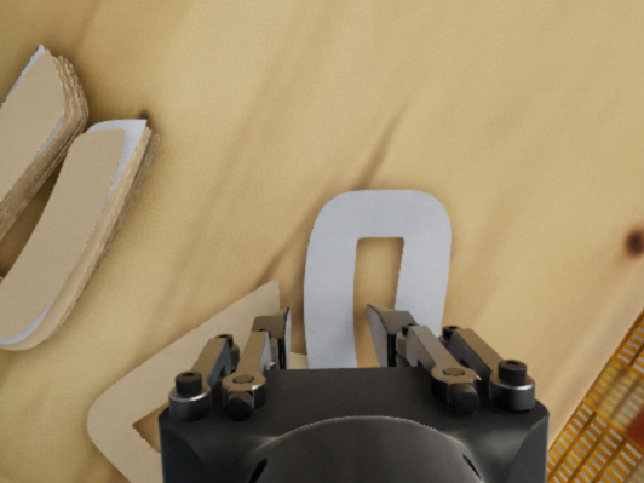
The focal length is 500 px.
greater camera distance (point (367, 383), point (389, 251)) = point (389, 251)
3D distance between point (170, 107) and point (6, 285) (metres) = 0.108
excess range of point (10, 454) relative to point (6, 285) (metres) = 0.035
3D dist point (389, 251) to point (541, 241) (metres) = 0.069
point (482, 188) z distance from camera (metres) = 0.228
camera-to-point (541, 241) distance (metres) = 0.232
point (170, 107) z-depth (metres) = 0.222
distance between point (367, 383) and point (482, 188) (metres) = 0.127
